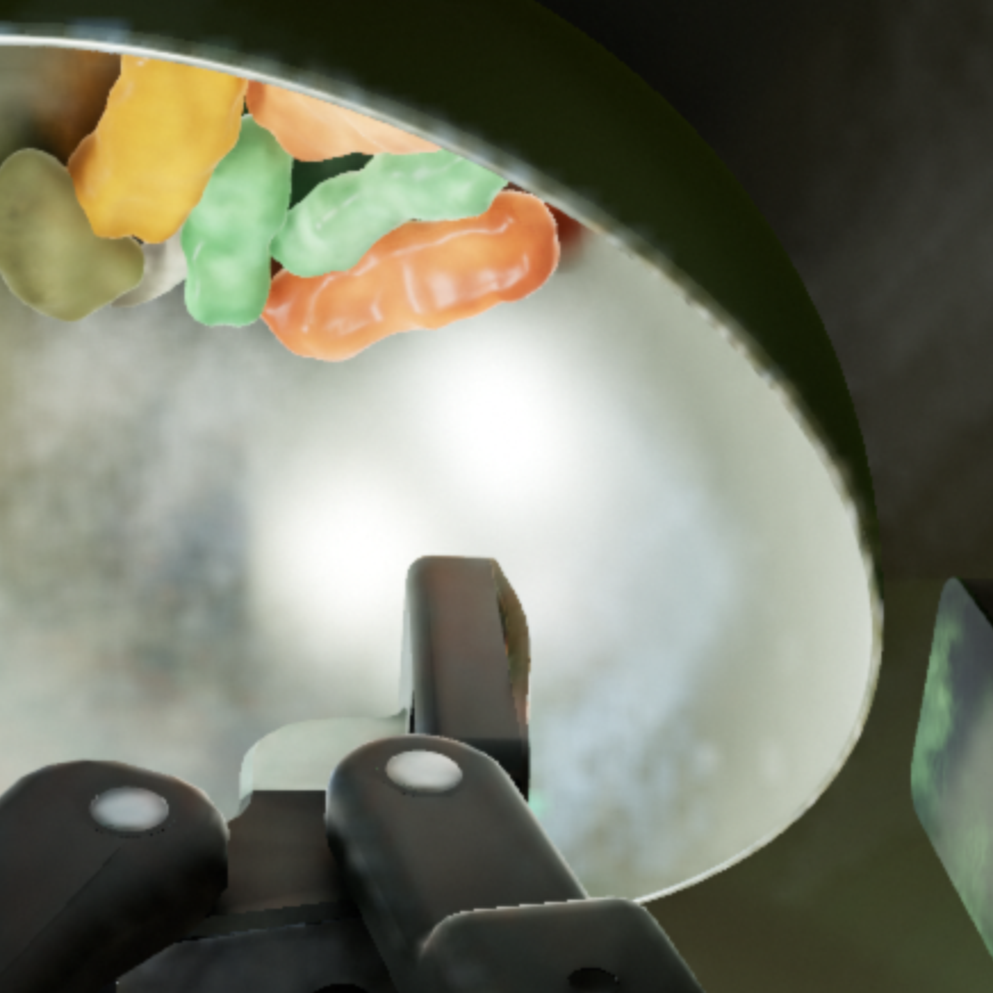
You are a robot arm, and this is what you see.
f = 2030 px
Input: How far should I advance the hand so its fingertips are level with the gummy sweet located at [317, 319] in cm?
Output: 5.6
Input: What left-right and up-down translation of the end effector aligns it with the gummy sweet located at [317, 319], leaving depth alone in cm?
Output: 3.4 left, then 1.5 up
